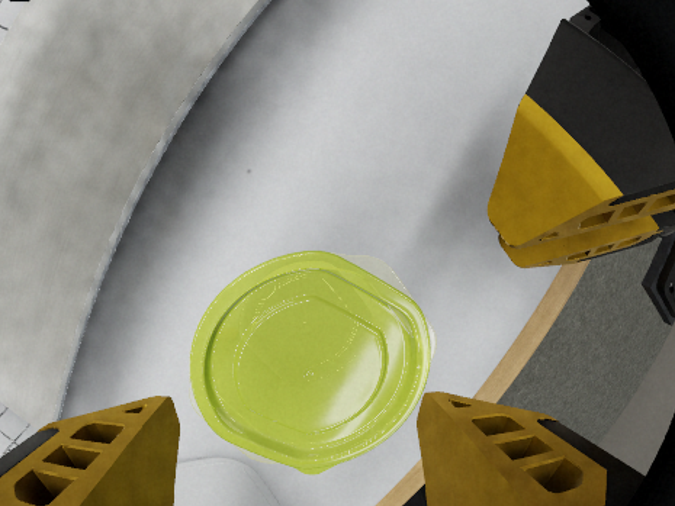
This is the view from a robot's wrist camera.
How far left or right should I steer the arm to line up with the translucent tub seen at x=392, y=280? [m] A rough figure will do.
right: 0.04 m
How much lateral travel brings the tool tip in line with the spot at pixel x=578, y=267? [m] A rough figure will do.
right: 0.22 m
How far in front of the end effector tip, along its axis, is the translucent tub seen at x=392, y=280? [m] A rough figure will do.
~0.05 m
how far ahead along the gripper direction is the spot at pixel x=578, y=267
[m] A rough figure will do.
~0.13 m
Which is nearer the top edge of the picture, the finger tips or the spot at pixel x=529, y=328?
the spot at pixel x=529, y=328
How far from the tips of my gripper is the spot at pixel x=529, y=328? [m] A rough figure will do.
~0.23 m
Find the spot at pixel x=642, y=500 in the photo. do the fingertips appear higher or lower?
higher
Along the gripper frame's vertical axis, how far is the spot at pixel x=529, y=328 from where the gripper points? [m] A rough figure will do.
down: 0.06 m
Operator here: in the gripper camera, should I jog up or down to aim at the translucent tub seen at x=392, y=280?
up
